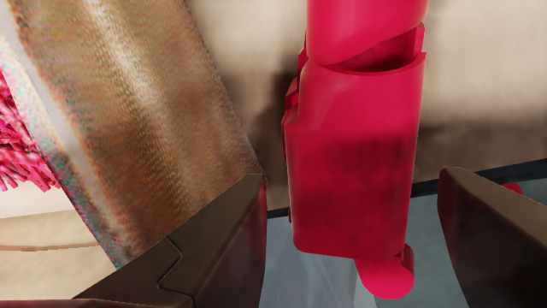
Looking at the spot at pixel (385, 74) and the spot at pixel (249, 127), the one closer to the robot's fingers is the spot at pixel (385, 74).
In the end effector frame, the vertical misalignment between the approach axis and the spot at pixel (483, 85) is 0.6 in up.
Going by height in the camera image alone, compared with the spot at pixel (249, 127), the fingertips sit lower.
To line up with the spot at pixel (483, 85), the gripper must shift right.
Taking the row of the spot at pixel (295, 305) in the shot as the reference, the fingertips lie above it.
